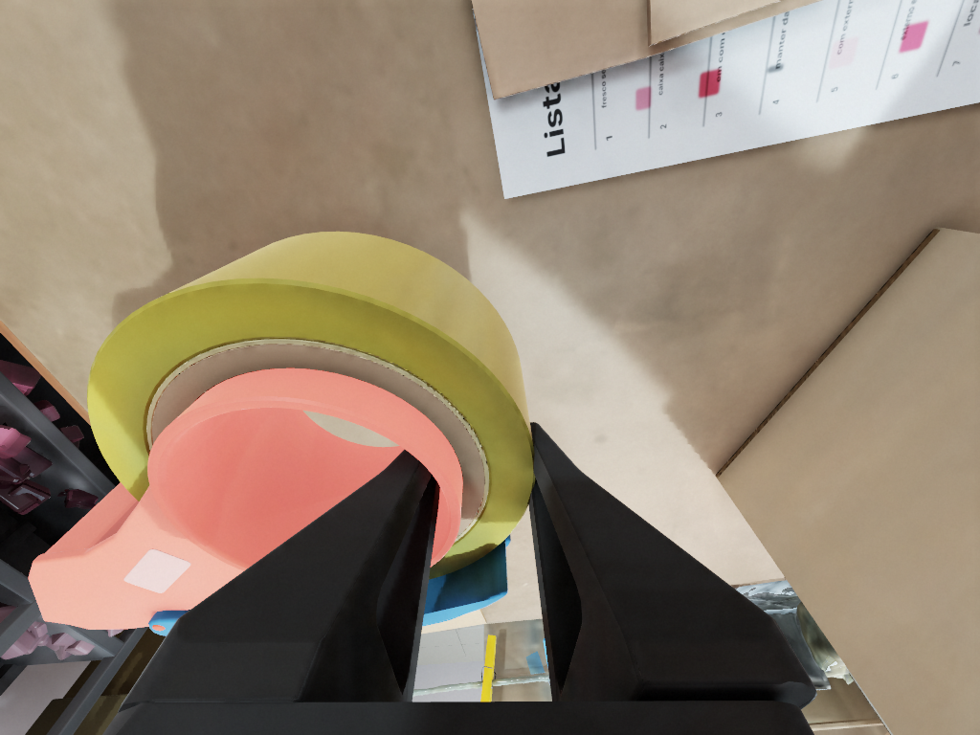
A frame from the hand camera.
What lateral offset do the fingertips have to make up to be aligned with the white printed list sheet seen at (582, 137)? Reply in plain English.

The sideways correction needed to align the end effector with the white printed list sheet seen at (582, 137) is 0.041m right.

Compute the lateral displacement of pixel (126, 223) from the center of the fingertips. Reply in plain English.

Compared with the fingertips, pixel (126, 223) sits off to the side by 0.166m left.

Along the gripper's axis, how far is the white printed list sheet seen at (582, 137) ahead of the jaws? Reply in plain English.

Along the tool axis, the white printed list sheet seen at (582, 137) sits beyond the tool tip by 0.090m.

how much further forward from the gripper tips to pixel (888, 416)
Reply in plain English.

Along the tool axis, pixel (888, 416) sits beyond the tool tip by 0.044m.

